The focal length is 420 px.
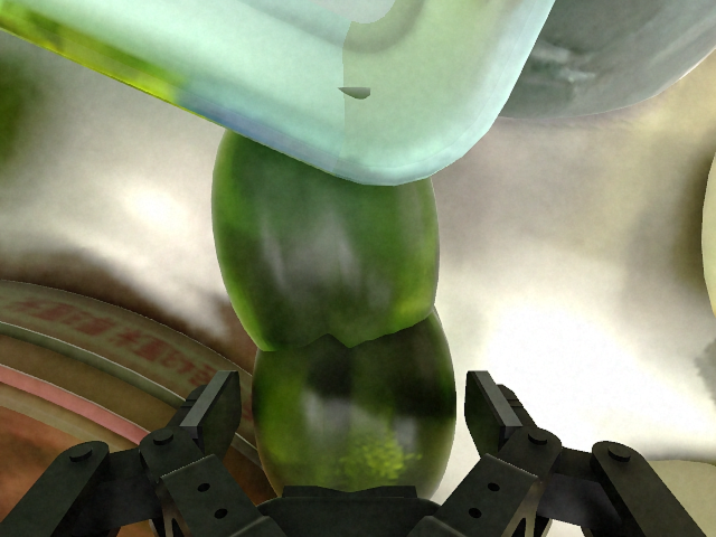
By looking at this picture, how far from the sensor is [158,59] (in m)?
0.10

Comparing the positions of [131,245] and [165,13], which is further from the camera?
[131,245]

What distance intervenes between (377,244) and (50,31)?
95 millimetres

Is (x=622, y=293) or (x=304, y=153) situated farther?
(x=622, y=293)

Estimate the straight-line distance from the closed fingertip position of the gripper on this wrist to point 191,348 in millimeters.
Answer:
92

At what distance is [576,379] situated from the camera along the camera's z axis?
0.21m

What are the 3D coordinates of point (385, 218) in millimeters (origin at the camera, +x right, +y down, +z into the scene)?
(8, -15, 122)

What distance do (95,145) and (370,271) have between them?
0.520 ft

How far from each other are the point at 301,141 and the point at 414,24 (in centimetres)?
9.6

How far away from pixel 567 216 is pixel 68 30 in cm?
19.6

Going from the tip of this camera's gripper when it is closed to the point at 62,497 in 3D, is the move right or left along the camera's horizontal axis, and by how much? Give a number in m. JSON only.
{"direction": "left", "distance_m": 0.064}

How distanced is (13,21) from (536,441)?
0.538 ft

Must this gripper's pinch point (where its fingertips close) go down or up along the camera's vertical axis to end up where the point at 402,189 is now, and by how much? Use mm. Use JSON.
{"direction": "up", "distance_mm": 70}

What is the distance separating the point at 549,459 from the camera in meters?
0.10

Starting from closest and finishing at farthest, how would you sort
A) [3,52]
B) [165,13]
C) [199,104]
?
[199,104] < [165,13] < [3,52]

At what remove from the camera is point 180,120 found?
0.19 metres

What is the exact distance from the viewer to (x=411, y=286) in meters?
0.13

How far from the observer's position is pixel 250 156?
123 millimetres

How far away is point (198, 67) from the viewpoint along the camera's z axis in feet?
0.33

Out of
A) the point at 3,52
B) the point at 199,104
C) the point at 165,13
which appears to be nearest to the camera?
the point at 199,104

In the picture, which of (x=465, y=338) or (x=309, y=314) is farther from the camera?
(x=465, y=338)

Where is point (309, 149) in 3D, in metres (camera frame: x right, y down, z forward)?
(-0.012, -0.029, 0.101)

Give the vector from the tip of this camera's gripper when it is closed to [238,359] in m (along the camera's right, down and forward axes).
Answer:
(-0.061, 0.002, 0.054)

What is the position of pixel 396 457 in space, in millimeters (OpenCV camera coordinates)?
(13, 61, 135)

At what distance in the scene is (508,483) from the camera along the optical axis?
8.9cm

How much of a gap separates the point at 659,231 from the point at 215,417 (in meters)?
0.21

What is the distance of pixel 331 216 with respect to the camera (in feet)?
0.39
